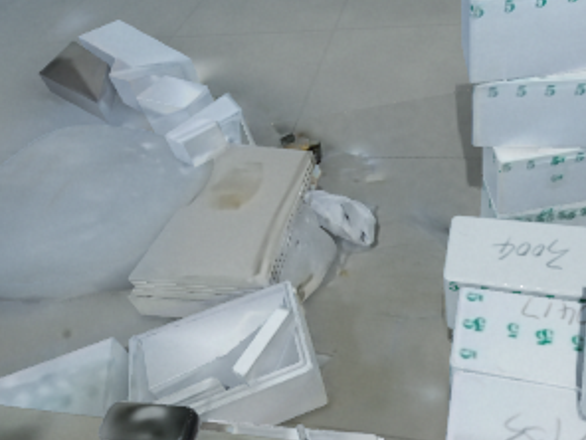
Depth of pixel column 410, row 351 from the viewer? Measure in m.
~1.18 meters
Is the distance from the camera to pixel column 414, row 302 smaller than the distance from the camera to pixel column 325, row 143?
Yes
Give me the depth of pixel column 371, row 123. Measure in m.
~1.72 meters
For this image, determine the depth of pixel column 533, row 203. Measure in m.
~1.09 meters
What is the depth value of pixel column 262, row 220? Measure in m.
~1.33 meters
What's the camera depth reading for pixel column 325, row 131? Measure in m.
~1.74 meters
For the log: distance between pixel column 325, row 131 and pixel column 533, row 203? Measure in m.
~0.82 meters
